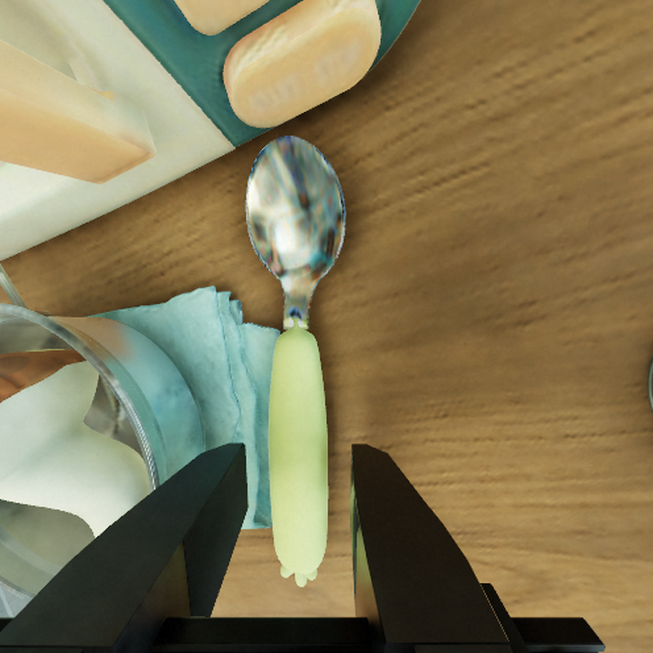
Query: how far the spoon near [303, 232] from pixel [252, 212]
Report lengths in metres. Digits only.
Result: 0.016
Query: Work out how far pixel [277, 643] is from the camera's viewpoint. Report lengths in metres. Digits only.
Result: 0.035
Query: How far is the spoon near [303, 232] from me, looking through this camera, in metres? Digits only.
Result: 0.076
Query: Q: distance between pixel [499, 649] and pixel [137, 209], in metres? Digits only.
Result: 0.143
